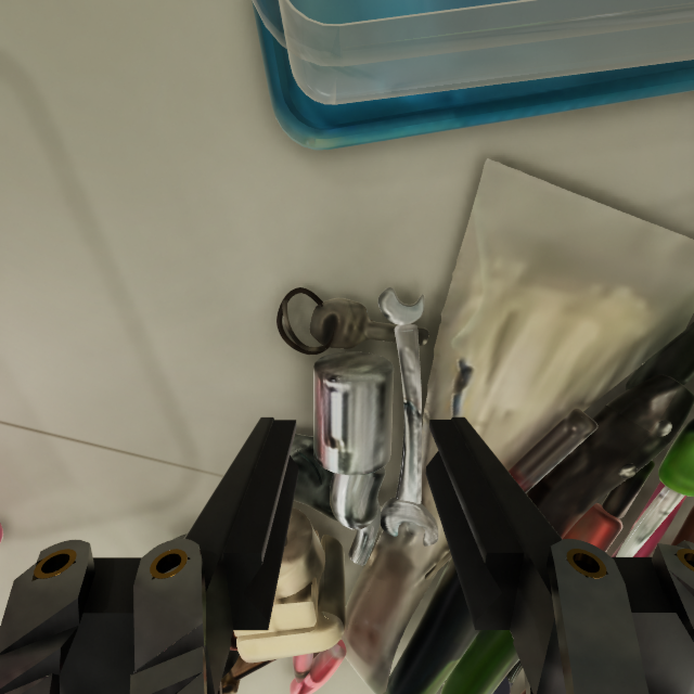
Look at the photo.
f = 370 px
Give me the depth of the key at (332, 320). No need to be exact. Reply in plain English.
From the viewpoint of this photo, the key at (332, 320) is 6 inches away.
How far is the silver open-end wrench at (411, 458) away from the surface at (656, 74)? No need to be exact. Reply in plain English.
A string stretched from the silver open-end wrench at (411, 458) to the surface at (656, 74) would measure 6 inches.
The surface at (277, 322): more than 3 inches from the lens or not?
Yes
Estimate depth: the surface at (656, 74). No need to be exact. Reply in plain English.
The surface at (656, 74) lies at roughly 5 inches from the camera.
Can you tell how far the chrome pipe fitting at (362, 376) is from the camera? No need to be exact. Reply in plain English.
Relative to the camera, the chrome pipe fitting at (362, 376) sits at a depth of 5 inches.
